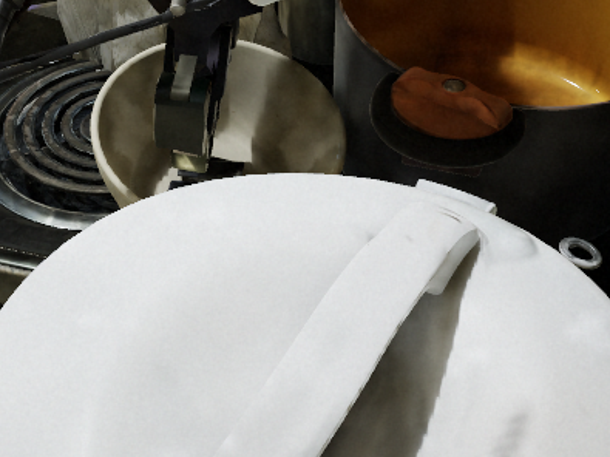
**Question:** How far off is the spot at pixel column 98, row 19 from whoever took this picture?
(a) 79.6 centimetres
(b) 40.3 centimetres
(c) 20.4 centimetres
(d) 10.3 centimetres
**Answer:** (a)

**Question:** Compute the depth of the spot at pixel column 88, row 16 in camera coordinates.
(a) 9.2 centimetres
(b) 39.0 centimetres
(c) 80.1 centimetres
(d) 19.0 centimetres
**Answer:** (c)

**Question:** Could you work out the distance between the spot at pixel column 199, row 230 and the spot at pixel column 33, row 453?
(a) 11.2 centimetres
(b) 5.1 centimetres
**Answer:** (a)

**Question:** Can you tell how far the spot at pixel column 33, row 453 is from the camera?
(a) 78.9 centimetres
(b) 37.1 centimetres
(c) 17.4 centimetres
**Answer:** (b)

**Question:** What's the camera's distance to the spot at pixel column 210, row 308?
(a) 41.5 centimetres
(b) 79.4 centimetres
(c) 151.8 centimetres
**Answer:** (a)

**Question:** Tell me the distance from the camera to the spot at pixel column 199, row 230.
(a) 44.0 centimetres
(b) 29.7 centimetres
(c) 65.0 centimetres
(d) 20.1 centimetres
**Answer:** (a)

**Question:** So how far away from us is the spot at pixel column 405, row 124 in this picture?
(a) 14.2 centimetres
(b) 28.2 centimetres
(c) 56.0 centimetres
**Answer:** (c)

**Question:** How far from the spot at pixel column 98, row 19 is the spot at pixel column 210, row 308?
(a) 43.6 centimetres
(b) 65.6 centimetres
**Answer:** (a)

